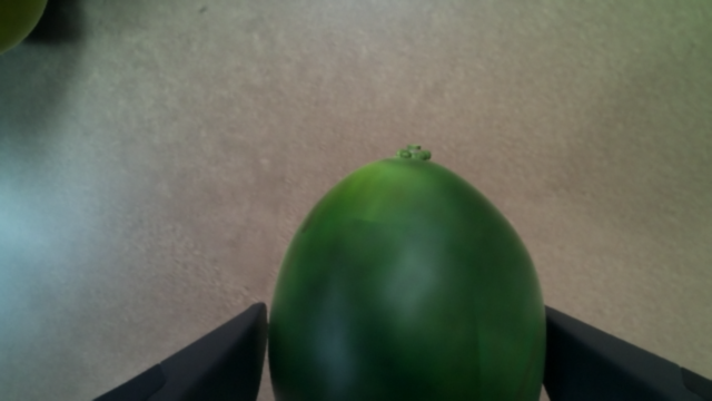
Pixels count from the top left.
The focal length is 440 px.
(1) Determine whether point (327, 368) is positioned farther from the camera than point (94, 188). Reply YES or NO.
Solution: NO
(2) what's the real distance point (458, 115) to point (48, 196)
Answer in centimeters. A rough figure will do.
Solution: 18
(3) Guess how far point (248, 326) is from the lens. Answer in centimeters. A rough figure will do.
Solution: 9
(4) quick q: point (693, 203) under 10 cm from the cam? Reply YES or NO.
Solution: NO
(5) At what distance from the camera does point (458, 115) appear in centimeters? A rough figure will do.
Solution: 18
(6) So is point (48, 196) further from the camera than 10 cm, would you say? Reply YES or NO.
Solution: YES
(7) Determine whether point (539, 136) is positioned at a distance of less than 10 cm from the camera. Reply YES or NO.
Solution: NO
